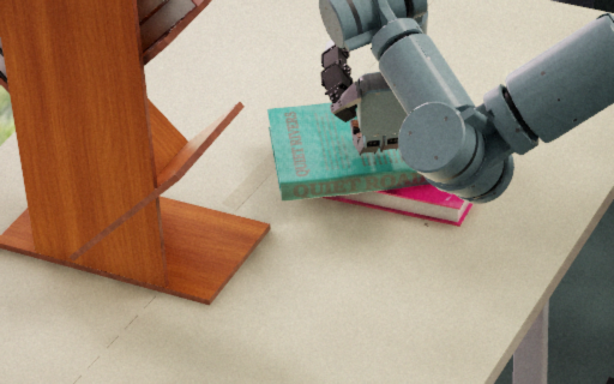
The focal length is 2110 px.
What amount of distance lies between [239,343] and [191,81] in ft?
1.887

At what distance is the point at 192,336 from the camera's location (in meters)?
2.479

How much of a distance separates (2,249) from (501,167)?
0.744m

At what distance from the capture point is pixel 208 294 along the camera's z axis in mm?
2526

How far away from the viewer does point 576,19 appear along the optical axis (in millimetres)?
3005

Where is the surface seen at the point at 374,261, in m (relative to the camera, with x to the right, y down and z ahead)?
(0.083, 0.084, 2.578)

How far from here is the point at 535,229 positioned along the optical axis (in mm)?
2612

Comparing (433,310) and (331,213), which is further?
(331,213)

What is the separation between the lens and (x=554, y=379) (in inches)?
141.61

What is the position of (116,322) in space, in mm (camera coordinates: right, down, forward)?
(-226, 155, 2508)

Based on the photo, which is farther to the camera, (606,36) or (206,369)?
(206,369)

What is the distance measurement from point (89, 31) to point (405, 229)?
506 mm

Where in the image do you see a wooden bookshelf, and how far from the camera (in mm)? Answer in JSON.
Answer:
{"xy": [108, 145], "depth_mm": 2447}

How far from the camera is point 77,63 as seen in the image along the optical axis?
239.5 centimetres

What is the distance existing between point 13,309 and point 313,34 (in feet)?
2.291

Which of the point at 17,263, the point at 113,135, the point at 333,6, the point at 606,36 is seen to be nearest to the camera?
the point at 606,36

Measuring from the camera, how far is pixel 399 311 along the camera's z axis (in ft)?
8.192

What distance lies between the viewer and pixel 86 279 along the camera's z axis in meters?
2.578
